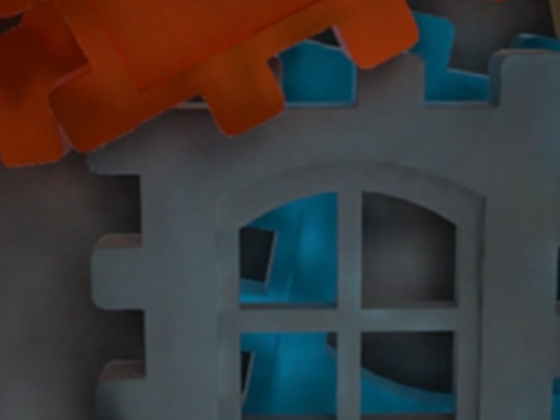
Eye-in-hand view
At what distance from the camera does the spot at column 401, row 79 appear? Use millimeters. 94 mm
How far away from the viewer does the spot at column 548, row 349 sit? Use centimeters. 10.1 cm
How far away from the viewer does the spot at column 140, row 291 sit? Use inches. 3.9 in
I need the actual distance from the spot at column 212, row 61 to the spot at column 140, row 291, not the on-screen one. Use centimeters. 2.6 cm
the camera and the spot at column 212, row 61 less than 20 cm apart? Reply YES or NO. YES
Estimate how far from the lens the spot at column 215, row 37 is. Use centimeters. 8.8 cm
